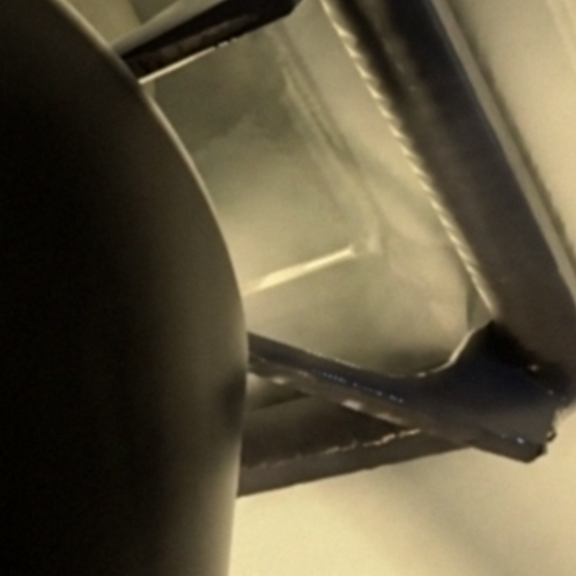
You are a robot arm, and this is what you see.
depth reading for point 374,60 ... 16.2 cm
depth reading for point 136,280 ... 10.1 cm
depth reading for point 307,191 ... 22.9 cm
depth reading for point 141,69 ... 14.4 cm
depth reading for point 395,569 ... 28.7 cm
